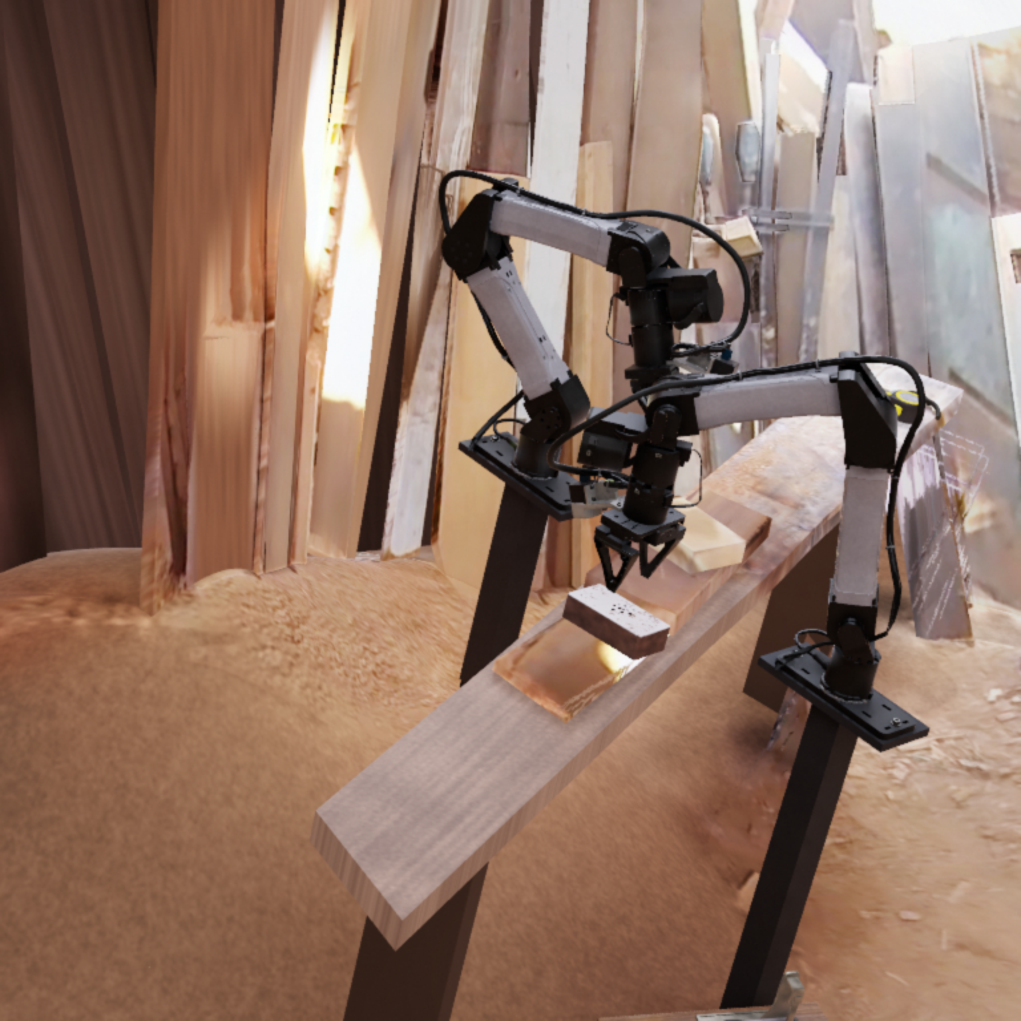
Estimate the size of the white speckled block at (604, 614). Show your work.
True size ≈ 14.4 cm
Edges: (568, 592), (663, 650)
Size in the image = √((663 - 568)² + (650 - 592)²) = 111 px
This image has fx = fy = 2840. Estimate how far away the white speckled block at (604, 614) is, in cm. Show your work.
Distance = focal length × true size / size in the image = 2840 × 14.4 / 111 = 368.4 cm
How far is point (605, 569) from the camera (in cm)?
363.3
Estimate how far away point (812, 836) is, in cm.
378.4
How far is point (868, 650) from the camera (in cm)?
361.7
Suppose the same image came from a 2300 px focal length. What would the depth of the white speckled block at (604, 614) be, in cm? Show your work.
Distance = focal length × true size / size in the image = 2300 × 14.4 / 111 = 298.4 cm
